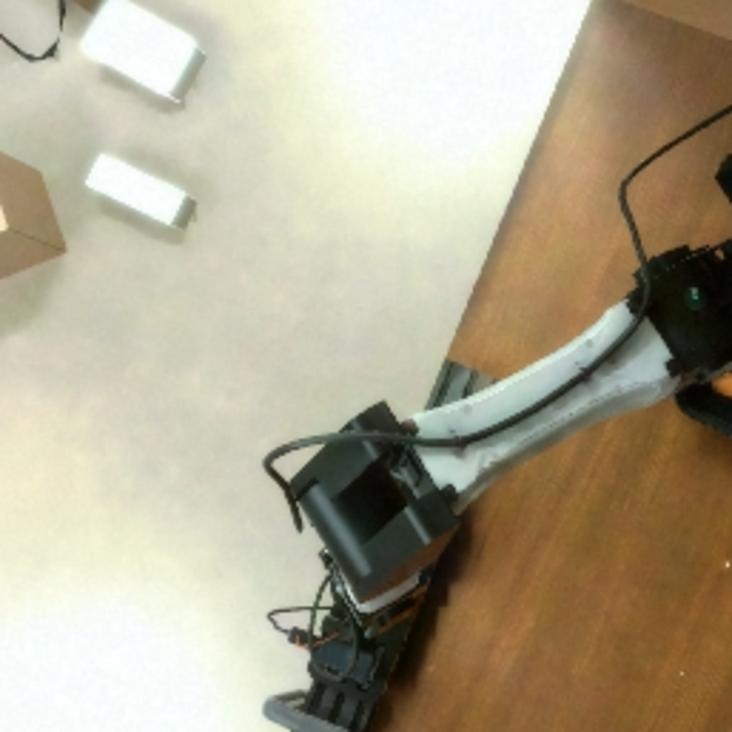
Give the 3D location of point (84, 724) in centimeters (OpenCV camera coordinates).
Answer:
(-37.9, 48.5, 237.2)

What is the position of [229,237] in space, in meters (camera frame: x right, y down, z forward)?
(-0.182, -0.171, 2.395)

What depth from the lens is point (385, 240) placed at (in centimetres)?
233.9

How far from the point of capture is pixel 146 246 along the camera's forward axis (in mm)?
2424

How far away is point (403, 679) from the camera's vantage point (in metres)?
1.518

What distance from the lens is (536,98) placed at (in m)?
2.308

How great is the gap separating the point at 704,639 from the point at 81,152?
132.1 cm

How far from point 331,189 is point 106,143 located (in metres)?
0.326

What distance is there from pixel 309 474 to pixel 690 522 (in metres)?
0.475

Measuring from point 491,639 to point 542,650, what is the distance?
1.82 inches

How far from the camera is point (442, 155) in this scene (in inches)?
91.81

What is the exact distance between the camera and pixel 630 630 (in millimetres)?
1472

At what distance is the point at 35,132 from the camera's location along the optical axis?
97.74 inches

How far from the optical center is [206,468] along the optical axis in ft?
7.768

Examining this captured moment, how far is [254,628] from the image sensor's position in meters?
2.326

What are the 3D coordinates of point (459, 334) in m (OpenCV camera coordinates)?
(0.083, -0.028, 1.539)
